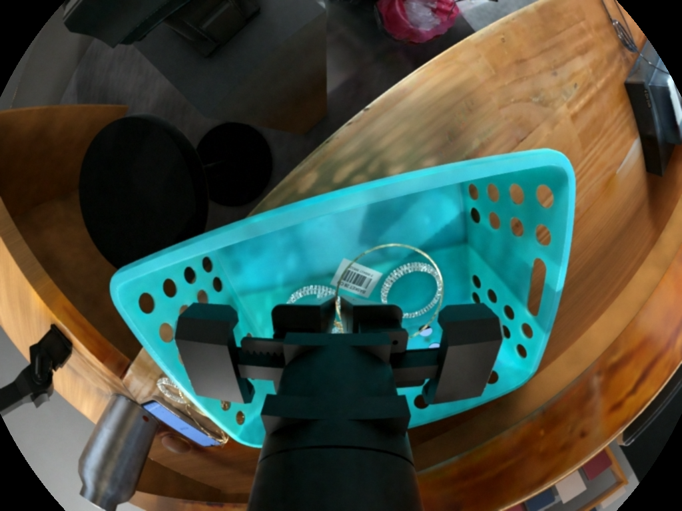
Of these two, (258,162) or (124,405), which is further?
(258,162)

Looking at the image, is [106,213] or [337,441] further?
[106,213]

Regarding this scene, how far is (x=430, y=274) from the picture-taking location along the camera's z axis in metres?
0.253

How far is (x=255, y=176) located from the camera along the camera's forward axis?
1083mm

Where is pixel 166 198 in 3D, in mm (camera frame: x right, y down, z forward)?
(-346, -113, 426)

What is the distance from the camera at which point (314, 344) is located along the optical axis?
0.109 metres

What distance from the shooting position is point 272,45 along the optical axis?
0.522 ft

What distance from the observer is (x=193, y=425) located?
0.371 meters

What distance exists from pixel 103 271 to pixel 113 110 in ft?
2.611

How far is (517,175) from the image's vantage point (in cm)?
14.2

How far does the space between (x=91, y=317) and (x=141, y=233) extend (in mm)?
739

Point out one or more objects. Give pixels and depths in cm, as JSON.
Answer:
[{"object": "silver metal bottle", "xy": [123, 442], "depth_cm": 27.8}, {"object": "silver beaded bangle", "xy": [420, 268], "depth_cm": 23.8}, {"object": "black stool", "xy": [125, 177], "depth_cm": 39.3}]

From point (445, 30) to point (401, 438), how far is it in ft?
3.944

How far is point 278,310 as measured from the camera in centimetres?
14.3

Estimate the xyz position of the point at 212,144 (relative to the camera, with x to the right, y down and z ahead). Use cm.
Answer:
(-58.1, -50.6, 100.1)

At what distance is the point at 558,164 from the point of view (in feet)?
0.320

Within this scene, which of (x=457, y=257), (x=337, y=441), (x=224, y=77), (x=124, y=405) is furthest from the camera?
(x=124, y=405)

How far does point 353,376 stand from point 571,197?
15.1 cm
